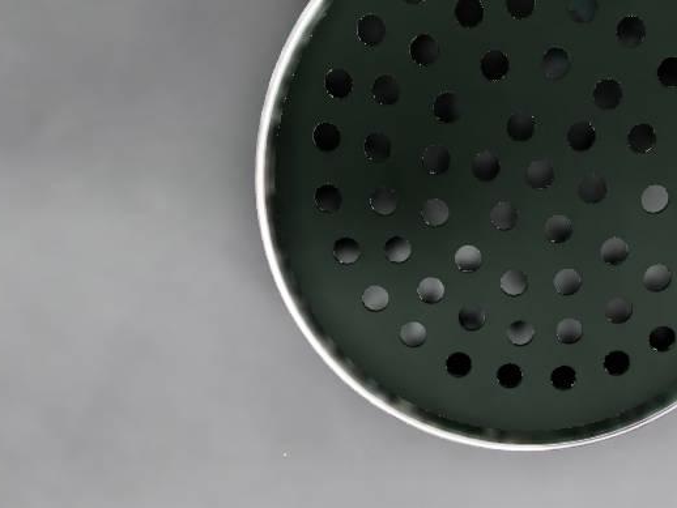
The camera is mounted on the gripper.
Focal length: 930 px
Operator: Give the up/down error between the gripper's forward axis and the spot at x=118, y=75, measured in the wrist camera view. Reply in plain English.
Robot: Roughly 0.025 m up.
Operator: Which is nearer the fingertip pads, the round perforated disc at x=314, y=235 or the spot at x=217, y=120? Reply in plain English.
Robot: The round perforated disc at x=314, y=235, it's closer.
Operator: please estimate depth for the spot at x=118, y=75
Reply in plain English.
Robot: Roughly 0.178 m from the viewpoint.
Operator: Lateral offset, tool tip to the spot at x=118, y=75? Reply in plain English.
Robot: 0.064 m to the left, approximately.
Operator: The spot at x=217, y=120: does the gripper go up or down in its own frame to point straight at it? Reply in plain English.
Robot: It's up in the gripper's frame.
